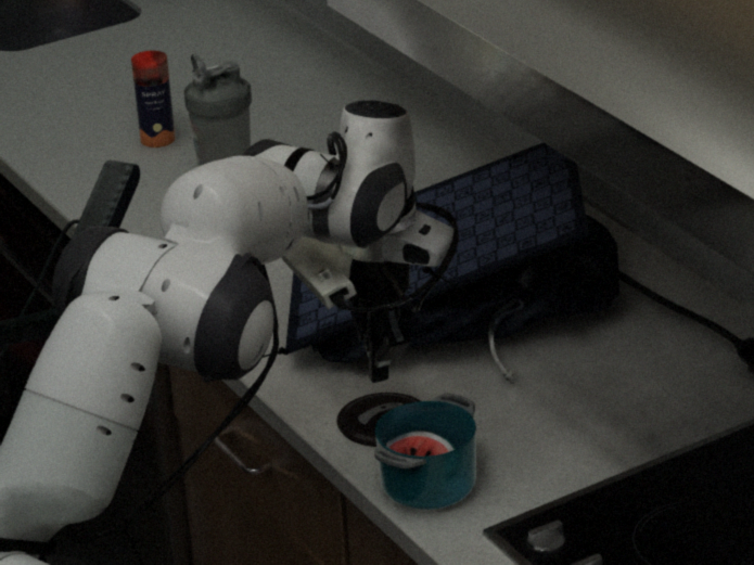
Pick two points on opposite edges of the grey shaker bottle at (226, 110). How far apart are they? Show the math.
Real size ~ 8.3 cm
Edges: (187, 110), (249, 110)
Size in the image = 249 - 187 = 62 px
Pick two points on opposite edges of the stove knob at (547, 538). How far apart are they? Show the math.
Real size ~ 4.1 cm
Edges: (528, 546), (562, 533)
Size in the image = sqrt((562 - 528)**2 + (546 - 533)**2) = 36 px
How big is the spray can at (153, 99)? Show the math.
Real size ~ 14.3 cm
Edges: (148, 51), (158, 147)
Size in the image = sqrt((158 - 148)**2 + (147 - 51)**2) = 97 px
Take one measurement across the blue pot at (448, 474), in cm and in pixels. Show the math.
Real size ~ 11.6 cm
Edges: (375, 451), (476, 451)
Size in the image = 476 - 375 = 101 px
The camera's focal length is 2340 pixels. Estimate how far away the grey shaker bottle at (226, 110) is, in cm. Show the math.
Depth = focal length * real size / size in the image = 2340 * 8.3 / 62 = 313.3 cm
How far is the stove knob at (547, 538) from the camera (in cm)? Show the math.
Depth = focal length * real size / size in the image = 2340 * 4.1 / 36 = 266.5 cm
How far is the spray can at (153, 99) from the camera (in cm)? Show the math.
Depth = focal length * real size / size in the image = 2340 * 14.3 / 97 = 345.0 cm
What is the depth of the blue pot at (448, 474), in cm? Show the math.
Depth = focal length * real size / size in the image = 2340 * 11.6 / 101 = 268.8 cm
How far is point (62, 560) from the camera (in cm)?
377.2
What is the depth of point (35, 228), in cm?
339.2
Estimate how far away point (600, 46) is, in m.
2.115
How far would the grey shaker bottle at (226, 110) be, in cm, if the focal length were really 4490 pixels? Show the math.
Depth = focal length * real size / size in the image = 4490 * 8.3 / 62 = 601.1 cm
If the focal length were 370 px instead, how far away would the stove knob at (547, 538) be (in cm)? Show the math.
Depth = focal length * real size / size in the image = 370 * 4.1 / 36 = 42.1 cm
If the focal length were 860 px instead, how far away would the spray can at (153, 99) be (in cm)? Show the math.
Depth = focal length * real size / size in the image = 860 * 14.3 / 97 = 126.8 cm
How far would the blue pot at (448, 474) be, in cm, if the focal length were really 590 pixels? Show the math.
Depth = focal length * real size / size in the image = 590 * 11.6 / 101 = 67.8 cm
